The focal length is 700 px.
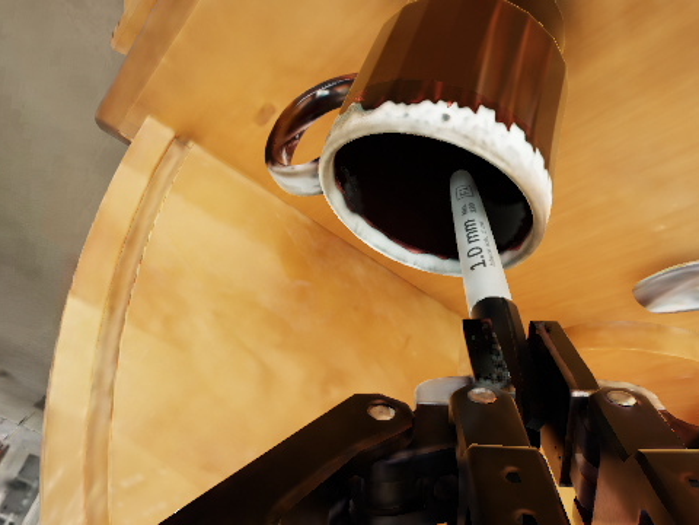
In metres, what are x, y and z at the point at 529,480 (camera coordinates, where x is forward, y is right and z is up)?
(0.093, 0.024, -0.029)

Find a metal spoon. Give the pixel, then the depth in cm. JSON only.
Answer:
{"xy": [667, 296], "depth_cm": 34.4}

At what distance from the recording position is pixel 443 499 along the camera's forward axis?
0.396 ft

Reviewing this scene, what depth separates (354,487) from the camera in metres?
0.125

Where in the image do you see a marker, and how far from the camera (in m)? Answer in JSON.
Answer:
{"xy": [462, 190], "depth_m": 0.240}

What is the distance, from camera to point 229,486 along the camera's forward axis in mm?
99

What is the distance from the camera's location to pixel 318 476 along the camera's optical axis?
3.99 inches

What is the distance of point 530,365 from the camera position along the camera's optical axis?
157 mm

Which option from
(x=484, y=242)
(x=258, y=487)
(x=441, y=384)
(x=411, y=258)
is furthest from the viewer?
(x=411, y=258)

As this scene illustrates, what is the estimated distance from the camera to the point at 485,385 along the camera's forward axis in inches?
5.00

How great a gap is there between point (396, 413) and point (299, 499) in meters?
0.027

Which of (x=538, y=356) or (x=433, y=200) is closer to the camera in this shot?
(x=538, y=356)

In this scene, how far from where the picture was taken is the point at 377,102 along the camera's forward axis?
19.8 centimetres

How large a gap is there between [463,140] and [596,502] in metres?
0.101

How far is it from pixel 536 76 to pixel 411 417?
0.437ft

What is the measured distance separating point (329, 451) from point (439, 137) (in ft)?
0.346

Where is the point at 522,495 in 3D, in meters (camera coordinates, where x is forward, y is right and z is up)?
(0.090, 0.023, -0.030)

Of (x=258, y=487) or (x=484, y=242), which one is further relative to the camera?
(x=484, y=242)

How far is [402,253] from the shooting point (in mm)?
249
